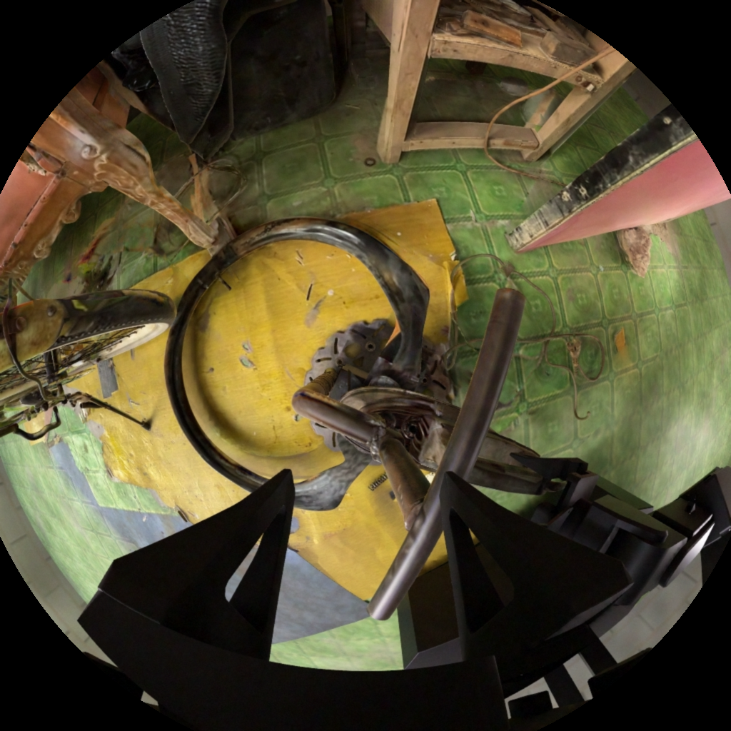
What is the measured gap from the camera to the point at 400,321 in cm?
36.0

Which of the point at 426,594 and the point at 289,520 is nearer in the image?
the point at 289,520

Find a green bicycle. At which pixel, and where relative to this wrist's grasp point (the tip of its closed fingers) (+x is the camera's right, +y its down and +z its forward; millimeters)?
[58, 330], offset (-275, -78, 35)

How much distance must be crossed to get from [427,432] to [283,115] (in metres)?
0.711

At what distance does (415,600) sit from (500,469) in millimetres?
442

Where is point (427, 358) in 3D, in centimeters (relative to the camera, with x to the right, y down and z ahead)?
(11.8, -1.4, 51.6)

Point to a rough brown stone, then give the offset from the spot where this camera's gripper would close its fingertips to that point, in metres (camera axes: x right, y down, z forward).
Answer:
(635, 240), offset (0.764, -0.401, 0.358)

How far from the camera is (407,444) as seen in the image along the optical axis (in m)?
0.361

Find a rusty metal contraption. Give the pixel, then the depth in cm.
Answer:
(426, 510), 12.2 cm

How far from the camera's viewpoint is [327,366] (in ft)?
1.699

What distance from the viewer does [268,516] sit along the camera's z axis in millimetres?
72

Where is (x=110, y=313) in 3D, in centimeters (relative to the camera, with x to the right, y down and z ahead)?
(-28.5, -5.8, 21.4)

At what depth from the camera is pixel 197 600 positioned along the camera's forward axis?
0.103 ft

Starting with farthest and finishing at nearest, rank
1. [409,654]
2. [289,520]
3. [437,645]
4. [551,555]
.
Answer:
[409,654]
[437,645]
[289,520]
[551,555]

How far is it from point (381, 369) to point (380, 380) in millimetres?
22

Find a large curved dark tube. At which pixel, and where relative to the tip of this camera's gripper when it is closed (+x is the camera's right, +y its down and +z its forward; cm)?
(402, 359), offset (4.9, -5.5, 27.8)

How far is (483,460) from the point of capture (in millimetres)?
265

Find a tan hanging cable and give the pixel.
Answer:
(488, 128)

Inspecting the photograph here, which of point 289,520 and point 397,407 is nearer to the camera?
point 289,520

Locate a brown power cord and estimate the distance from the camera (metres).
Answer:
(507, 268), 0.501 metres

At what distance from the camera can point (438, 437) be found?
315 mm

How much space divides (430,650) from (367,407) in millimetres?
484

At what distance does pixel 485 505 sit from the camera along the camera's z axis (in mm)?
68
